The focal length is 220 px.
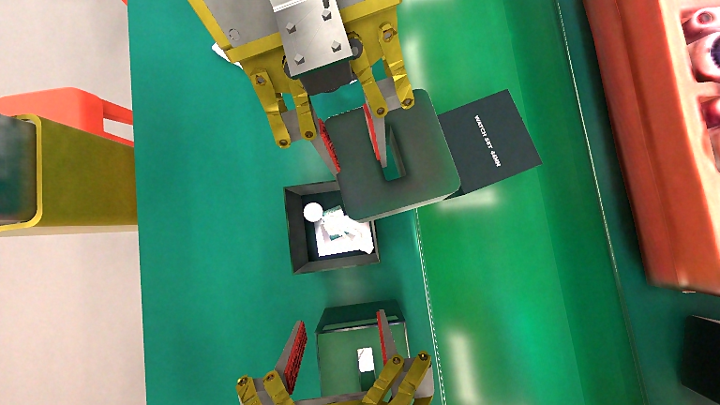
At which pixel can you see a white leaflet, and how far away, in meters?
(320, 238), 0.335 meters

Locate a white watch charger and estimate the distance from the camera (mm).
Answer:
[314,215], 322 mm

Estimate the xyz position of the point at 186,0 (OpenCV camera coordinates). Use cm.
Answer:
(-29.2, -34.0, 37.6)

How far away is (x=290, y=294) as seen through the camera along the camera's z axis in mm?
333

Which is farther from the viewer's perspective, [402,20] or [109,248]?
[109,248]

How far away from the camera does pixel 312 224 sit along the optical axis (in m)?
0.339

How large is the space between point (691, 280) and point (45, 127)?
33.54 inches

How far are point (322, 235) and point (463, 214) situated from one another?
0.730ft

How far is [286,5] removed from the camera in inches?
3.86

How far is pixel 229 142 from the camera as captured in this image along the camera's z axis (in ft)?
1.161

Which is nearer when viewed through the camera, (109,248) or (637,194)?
(637,194)

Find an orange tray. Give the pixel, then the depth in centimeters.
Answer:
(623,83), 34.0 centimeters

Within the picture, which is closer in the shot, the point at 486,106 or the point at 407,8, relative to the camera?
the point at 486,106

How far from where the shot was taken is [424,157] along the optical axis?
201 millimetres

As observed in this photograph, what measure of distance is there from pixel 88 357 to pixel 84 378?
9.0 centimetres

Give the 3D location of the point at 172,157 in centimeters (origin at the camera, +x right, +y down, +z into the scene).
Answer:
(-29.5, -7.0, 35.3)

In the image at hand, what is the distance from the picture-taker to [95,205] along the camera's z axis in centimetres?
32.3

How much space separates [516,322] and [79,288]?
5.724ft

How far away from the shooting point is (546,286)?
0.343 meters

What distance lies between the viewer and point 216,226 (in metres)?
0.343
